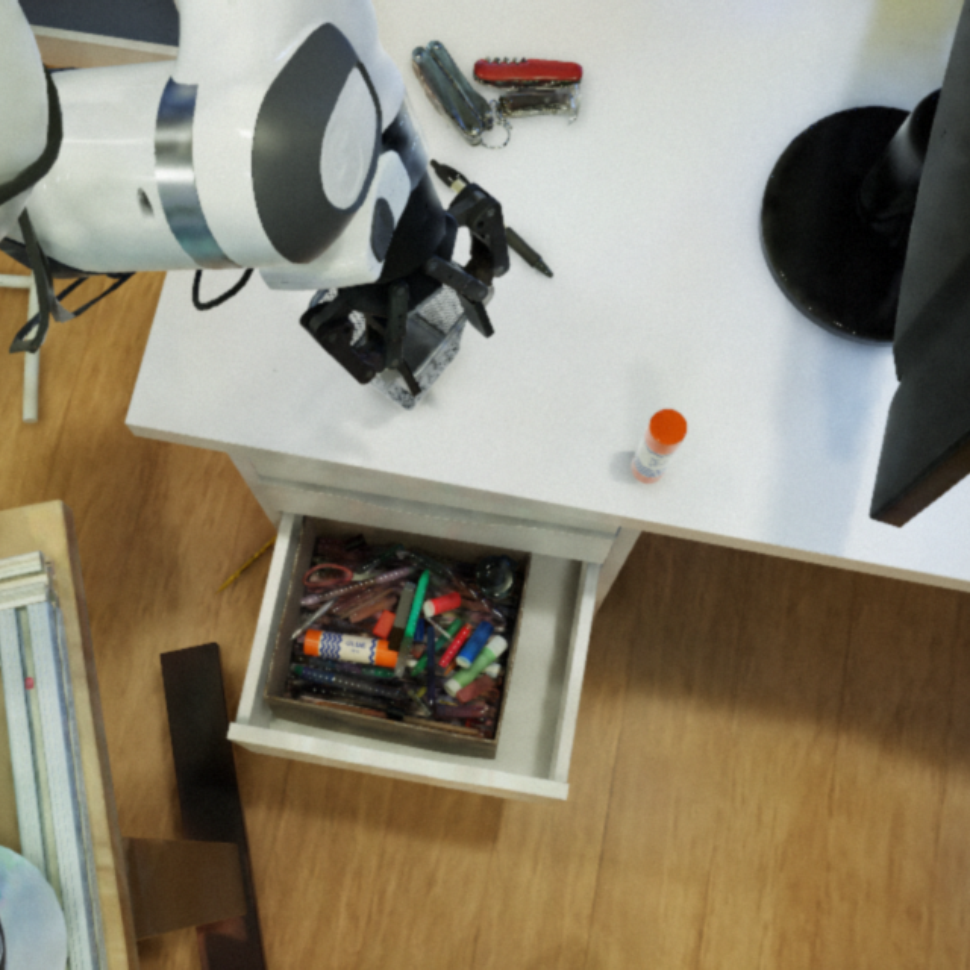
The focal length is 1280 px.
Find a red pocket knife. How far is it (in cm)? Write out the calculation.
Location: (503, 75)
Opposite edges: (473, 72), (581, 78)
Apparent size = sqrt((581 - 473)^2 + (78 - 72)^2) = 108 px
Actual size ≈ 9.1 cm
Distance from the camera = focal length * actual size / apparent size = 1280 * 9.1 / 108 = 107.9 cm
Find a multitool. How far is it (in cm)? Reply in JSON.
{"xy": [443, 68], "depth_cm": 107.8}
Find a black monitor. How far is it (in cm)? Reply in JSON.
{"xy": [963, 276], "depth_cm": 71.7}
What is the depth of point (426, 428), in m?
1.006
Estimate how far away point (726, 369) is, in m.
1.016
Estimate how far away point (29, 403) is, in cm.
177.5
